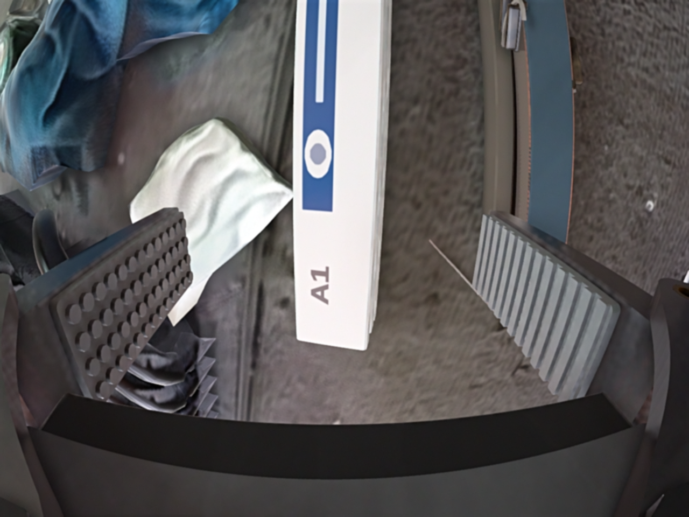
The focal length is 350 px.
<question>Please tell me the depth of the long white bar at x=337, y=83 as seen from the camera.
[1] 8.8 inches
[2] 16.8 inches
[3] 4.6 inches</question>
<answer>[3] 4.6 inches</answer>
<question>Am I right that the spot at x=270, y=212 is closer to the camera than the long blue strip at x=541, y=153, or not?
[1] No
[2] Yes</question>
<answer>[1] No</answer>
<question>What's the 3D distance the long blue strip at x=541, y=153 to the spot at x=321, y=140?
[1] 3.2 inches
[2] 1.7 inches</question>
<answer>[1] 3.2 inches</answer>
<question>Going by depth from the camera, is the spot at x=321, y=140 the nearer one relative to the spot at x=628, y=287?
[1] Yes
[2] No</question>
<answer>[2] No</answer>
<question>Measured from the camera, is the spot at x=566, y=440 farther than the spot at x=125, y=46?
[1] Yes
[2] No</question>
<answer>[2] No</answer>
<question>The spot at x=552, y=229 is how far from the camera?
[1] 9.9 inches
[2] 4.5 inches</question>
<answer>[2] 4.5 inches</answer>
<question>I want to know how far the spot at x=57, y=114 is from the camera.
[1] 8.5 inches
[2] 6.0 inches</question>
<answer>[2] 6.0 inches</answer>
